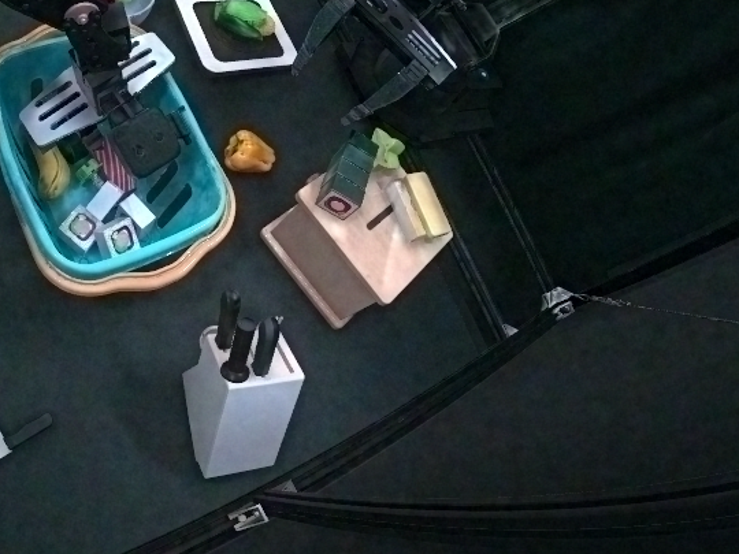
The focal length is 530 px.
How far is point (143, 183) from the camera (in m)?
0.551
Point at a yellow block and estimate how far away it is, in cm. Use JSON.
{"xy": [431, 207], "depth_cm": 58.7}
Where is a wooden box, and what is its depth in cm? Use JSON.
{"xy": [330, 261], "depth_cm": 57.3}
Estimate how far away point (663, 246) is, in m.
0.702
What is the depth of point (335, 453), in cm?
53.5
